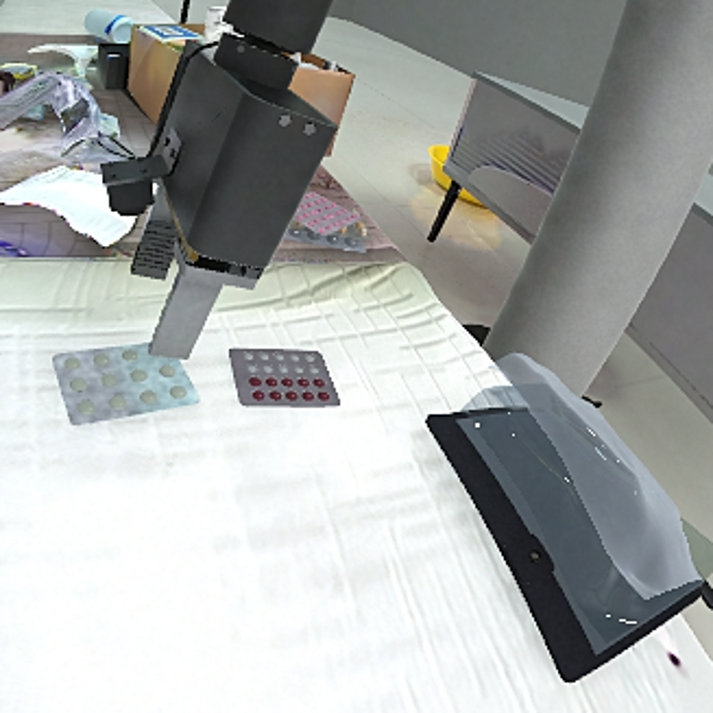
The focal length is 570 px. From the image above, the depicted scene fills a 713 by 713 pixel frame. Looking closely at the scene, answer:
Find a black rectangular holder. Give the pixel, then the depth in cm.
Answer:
(618, 524), 26.7 cm

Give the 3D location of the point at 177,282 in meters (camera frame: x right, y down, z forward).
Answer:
(-0.088, -0.036, 0.271)

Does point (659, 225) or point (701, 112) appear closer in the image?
point (701, 112)

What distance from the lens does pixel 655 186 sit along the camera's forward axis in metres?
0.60

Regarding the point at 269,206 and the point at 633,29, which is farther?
the point at 633,29

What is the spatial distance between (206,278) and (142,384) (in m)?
0.09

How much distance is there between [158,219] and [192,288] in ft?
0.29

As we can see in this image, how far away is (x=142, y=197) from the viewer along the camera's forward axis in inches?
10.55

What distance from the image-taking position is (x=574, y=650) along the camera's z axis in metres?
0.26

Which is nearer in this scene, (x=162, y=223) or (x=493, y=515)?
(x=493, y=515)

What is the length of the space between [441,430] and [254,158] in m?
0.20

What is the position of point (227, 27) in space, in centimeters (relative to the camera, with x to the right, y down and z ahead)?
(-13.4, -37.2, 56.2)

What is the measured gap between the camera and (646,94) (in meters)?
0.56

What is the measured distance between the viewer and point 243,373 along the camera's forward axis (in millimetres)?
345

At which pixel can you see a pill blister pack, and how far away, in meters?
(286, 369), 0.357 meters

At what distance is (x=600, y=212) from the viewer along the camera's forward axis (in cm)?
64.8

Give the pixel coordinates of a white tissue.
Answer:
[88, 192]

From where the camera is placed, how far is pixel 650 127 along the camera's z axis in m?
0.57

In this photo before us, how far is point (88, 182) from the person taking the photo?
44.3cm

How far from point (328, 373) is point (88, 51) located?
70.6cm
